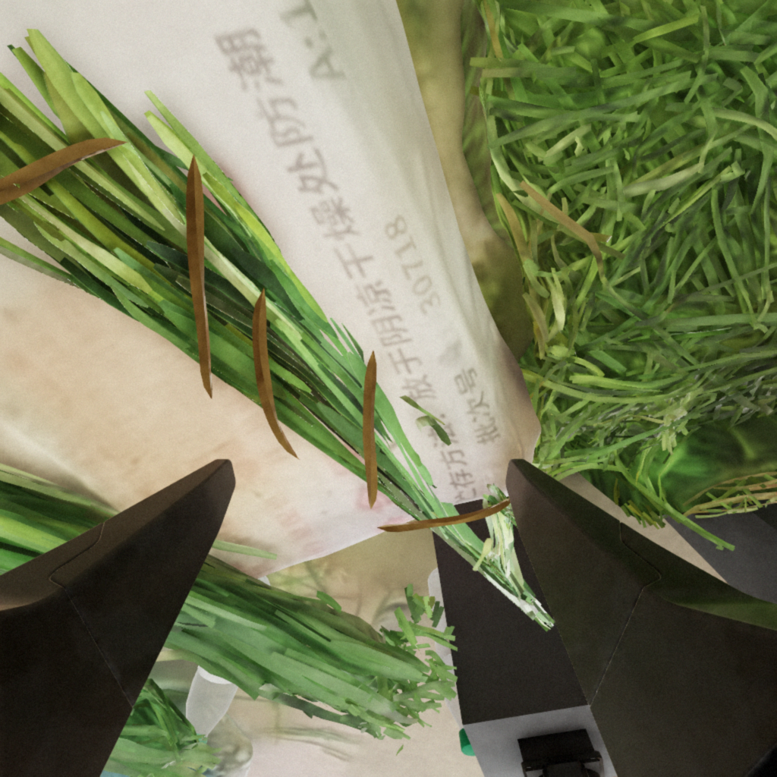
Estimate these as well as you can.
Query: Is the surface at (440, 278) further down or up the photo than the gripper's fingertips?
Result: up
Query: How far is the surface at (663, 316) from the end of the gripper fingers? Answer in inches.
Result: 9 inches
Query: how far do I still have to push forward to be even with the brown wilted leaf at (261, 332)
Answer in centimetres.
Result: 3 centimetres
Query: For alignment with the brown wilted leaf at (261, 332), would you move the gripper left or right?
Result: left
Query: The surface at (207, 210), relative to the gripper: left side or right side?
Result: left
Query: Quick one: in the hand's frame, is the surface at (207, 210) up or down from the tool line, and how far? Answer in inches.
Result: up: 3 inches
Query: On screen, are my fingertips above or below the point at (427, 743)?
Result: above
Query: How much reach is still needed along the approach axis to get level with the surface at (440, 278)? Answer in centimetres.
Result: 7 centimetres
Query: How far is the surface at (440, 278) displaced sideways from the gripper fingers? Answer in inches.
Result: right: 1 inch
